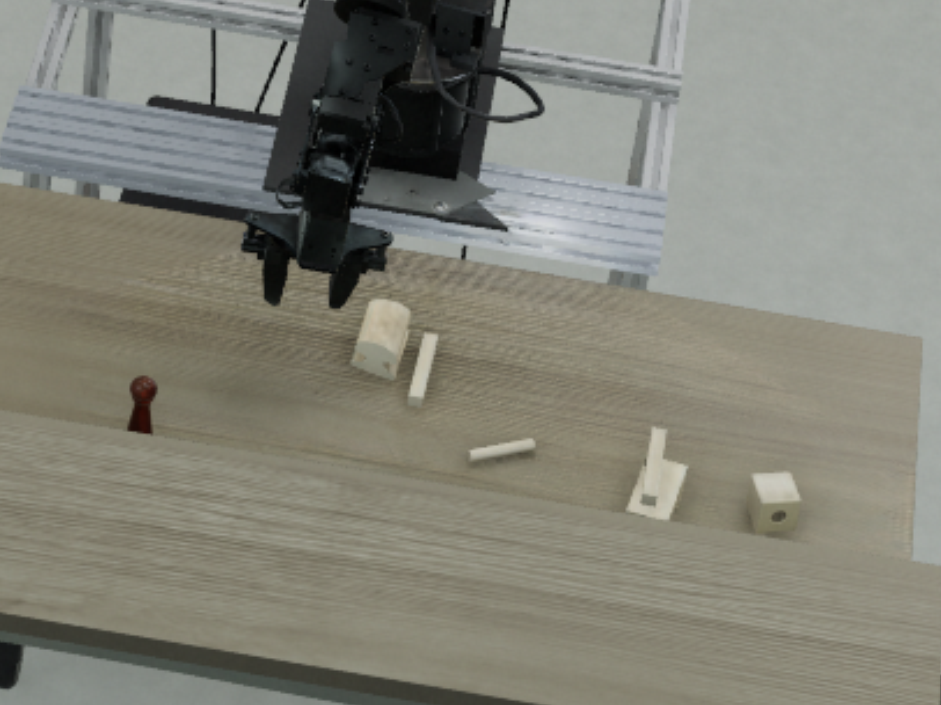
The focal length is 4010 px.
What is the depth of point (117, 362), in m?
2.827
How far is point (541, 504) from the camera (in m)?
2.566
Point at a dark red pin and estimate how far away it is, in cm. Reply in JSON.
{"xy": [142, 409], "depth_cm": 271.9}
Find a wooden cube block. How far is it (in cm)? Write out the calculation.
Pixel: (772, 490)
Edge pixels: (774, 473), (774, 530)
Apparent size = 530 − 473 = 57 px
Actual size ≈ 3.9 cm
Distance = focal length × actual size / apparent size = 4010 × 3.9 / 57 = 274.4 cm
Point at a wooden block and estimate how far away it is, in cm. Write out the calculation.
Pixel: (371, 358)
Edge pixels: (371, 372), (393, 301)
Apparent size = √((393 − 371)² + (372 − 301)²) = 74 px
Actual size ≈ 5.5 cm
Distance = focal length × actual size / apparent size = 4010 × 5.5 / 74 = 298.0 cm
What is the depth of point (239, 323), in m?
2.872
